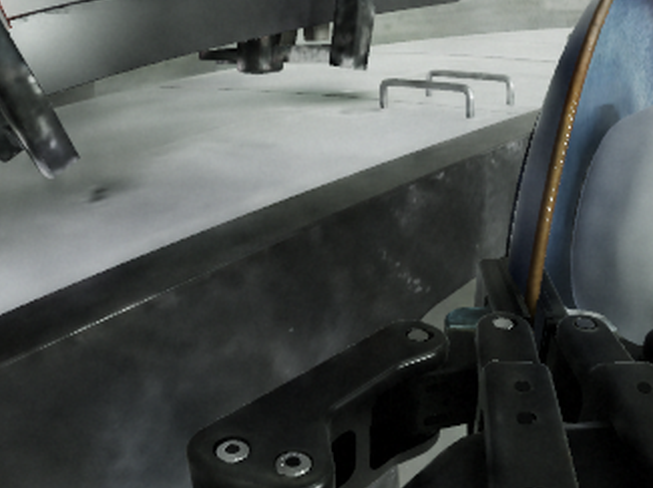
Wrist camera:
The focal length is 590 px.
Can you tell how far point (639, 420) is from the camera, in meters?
0.080 meters
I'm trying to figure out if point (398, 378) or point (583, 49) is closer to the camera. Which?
point (398, 378)
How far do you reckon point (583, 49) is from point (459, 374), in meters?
0.086 meters
